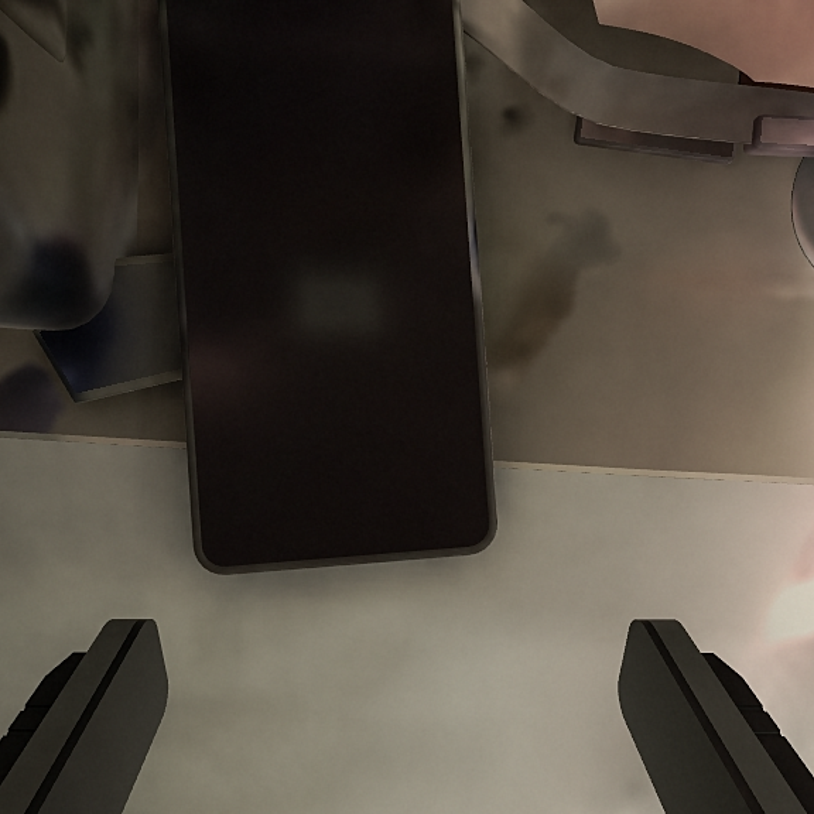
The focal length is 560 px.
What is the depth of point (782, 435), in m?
0.159
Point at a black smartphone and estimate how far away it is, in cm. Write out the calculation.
Position in the image: (379, 166)
Endpoints: (176, 288), (480, 269)
Size in the image = sqrt((480 - 176)**2 + (288 - 269)**2) = 305 px
Physical size ~ 7.5 cm
Depth = focal length * physical size / size in the image = 560 * 7.5 / 305 = 13.8 cm
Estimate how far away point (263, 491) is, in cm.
13.7
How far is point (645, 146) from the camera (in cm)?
15.1
